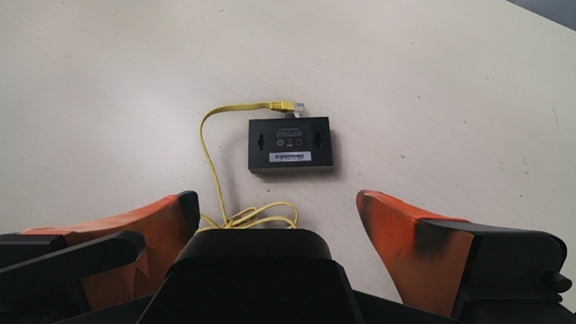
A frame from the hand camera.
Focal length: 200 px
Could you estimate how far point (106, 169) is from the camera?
21.6 centimeters.
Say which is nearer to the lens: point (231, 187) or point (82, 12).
Point (231, 187).
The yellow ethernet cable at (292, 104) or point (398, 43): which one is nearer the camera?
The yellow ethernet cable at (292, 104).
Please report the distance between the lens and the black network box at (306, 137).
20.0 centimeters.
